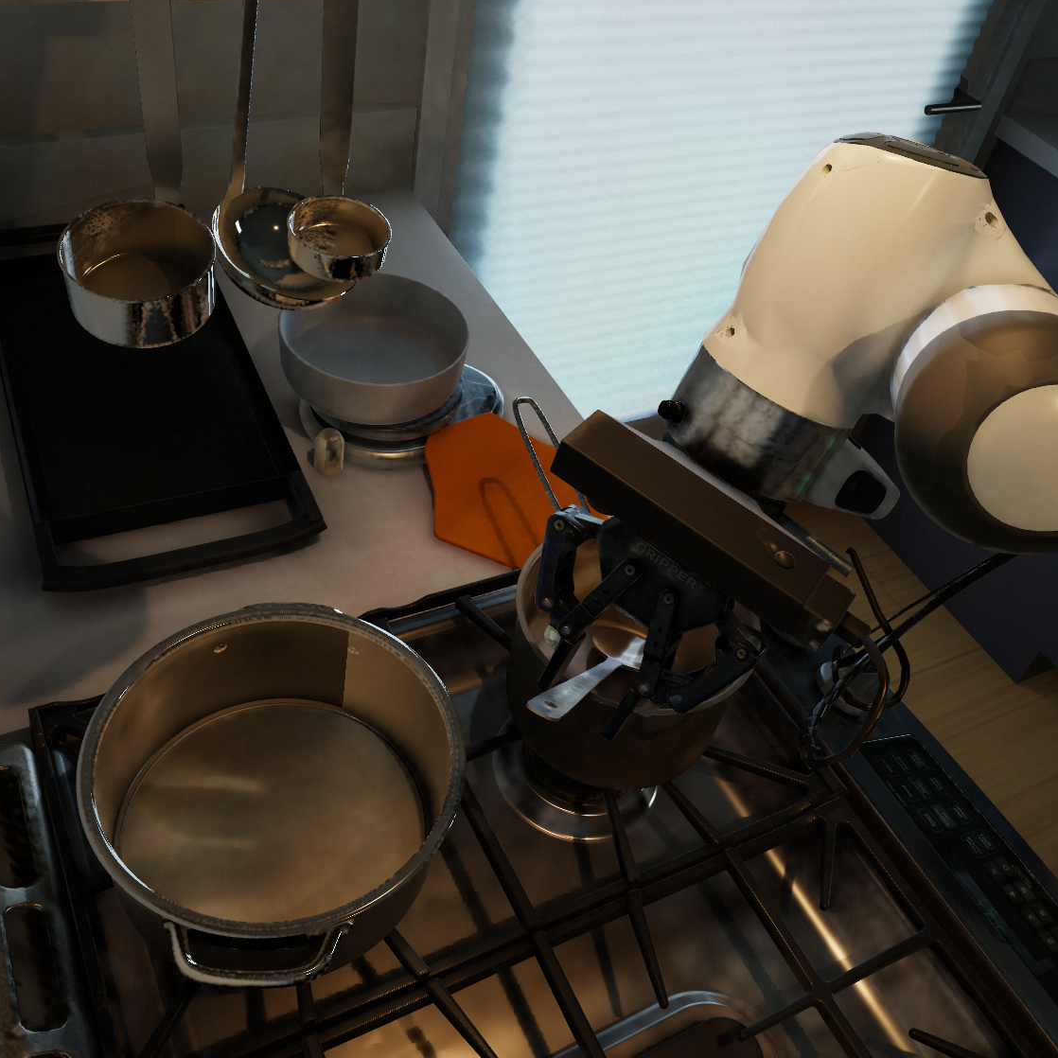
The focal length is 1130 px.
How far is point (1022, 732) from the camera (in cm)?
211.6
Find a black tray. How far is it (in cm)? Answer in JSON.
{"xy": [170, 416], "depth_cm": 104.0}
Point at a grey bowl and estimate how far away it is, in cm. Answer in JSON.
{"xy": [380, 354], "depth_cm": 110.4}
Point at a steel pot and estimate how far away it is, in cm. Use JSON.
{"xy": [260, 843], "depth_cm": 71.9}
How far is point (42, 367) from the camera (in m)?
1.062
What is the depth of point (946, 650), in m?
2.240
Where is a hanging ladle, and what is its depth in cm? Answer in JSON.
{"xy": [238, 238], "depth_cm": 59.6}
